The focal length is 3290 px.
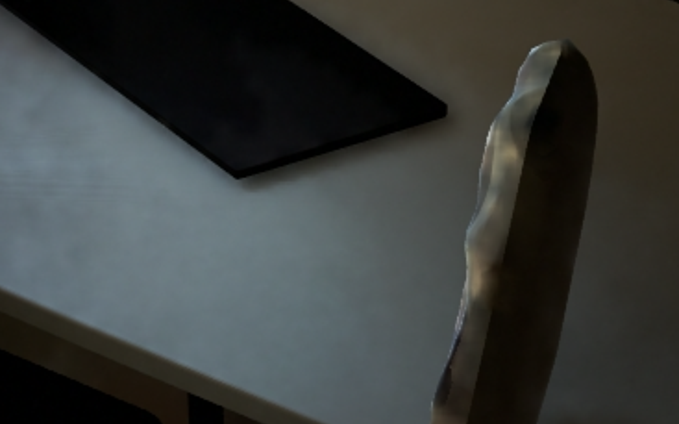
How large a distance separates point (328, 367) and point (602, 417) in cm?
16.0

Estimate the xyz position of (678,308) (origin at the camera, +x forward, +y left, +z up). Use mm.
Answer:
(1934, -199, -57)

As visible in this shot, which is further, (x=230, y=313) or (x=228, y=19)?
(x=228, y=19)

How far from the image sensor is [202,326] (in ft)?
6.304

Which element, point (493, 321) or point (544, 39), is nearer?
point (493, 321)

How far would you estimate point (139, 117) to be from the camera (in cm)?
204.5

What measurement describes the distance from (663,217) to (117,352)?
1.117 ft

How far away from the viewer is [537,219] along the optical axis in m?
1.759

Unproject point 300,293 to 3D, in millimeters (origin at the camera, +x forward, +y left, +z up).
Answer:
(1940, 23, -48)

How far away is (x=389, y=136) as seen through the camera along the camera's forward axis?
2.034 metres

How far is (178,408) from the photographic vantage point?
268.0 centimetres

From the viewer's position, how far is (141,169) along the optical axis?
2.013 metres

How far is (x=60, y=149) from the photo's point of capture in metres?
2.025

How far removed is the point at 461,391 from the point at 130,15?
1.505ft

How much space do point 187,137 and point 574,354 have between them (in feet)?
0.943

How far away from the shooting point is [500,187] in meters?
1.762

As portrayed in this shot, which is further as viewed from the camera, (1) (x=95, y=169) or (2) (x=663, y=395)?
(1) (x=95, y=169)

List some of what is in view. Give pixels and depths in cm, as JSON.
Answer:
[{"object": "elongated faceted slab", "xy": [513, 247], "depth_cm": 175.4}]
